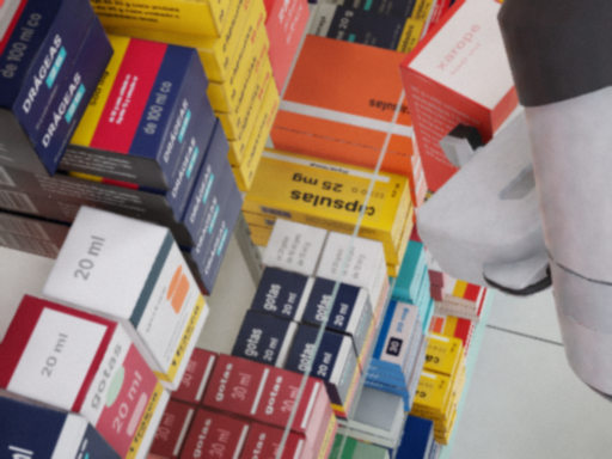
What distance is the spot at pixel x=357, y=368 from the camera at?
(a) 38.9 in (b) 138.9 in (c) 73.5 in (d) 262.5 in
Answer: a
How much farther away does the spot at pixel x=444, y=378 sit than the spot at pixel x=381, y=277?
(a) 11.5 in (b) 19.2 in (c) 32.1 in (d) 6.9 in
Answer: b
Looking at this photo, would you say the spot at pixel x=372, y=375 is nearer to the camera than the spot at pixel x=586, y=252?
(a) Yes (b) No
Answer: b
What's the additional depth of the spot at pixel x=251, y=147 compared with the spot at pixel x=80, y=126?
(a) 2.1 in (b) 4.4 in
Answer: b
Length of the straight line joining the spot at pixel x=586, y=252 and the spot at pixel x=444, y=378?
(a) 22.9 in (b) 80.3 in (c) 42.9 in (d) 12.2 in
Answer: c
